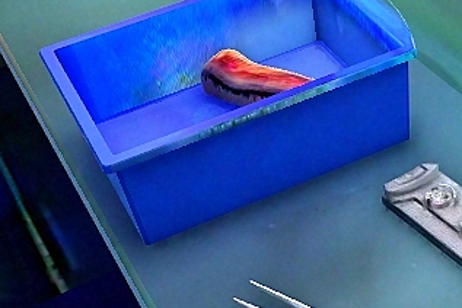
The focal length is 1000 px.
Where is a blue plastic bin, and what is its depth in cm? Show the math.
Position in the image: (177, 180)
Opposite edges: (90, 149), (406, 22)
Span in the image = sqrt((406 - 90)^2 + (149 - 22)^2) = 341 px
Real span ≈ 21.0 cm
Depth = focal length * real span / span in the image = 1000 * 21.0 / 341 = 61.6 cm
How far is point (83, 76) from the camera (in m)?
0.669
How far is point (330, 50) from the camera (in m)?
0.728
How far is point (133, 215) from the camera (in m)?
0.588
